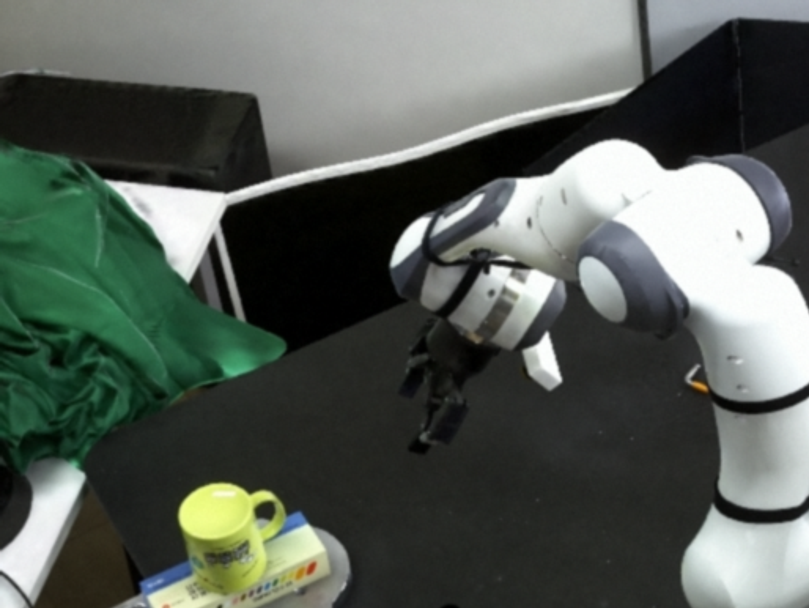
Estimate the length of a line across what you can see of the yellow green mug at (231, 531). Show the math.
True size ≈ 12.5 cm
Endpoints: (231, 483), (231, 593)
Apparent size = 593 − 483 = 110 px
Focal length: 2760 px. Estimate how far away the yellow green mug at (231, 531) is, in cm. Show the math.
Depth = focal length × true size ÷ apparent size = 2760 × 12.5 ÷ 110 = 313.6 cm
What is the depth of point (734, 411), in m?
2.548
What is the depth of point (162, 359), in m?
3.546
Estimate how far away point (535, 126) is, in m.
4.121
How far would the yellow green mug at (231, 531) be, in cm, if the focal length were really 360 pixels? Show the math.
Depth = focal length × true size ÷ apparent size = 360 × 12.5 ÷ 110 = 40.9 cm
